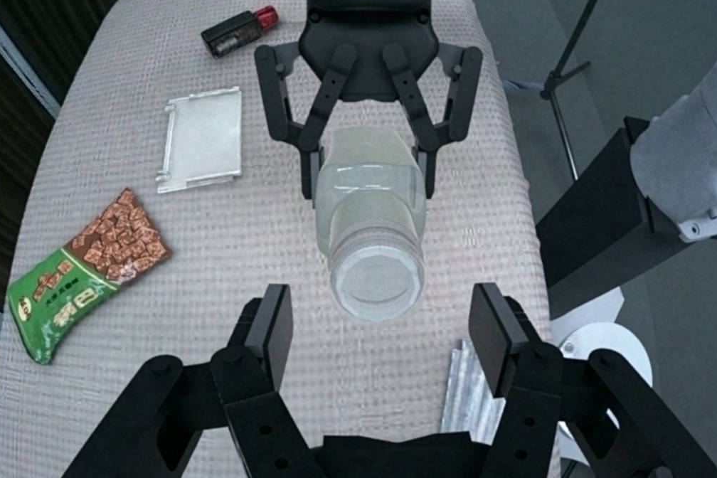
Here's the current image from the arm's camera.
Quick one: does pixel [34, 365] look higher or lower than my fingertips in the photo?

lower

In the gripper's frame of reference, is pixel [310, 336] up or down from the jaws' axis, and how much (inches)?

down by 6

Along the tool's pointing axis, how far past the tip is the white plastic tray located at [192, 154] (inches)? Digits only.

13

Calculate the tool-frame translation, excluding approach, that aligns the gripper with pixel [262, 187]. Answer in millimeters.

left by 112 / down by 44

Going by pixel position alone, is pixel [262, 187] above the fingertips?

yes

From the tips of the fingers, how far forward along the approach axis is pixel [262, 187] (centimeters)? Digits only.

29

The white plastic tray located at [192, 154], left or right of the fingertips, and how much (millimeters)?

left by 200

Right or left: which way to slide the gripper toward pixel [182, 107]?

left

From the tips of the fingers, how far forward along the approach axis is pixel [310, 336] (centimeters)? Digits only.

18

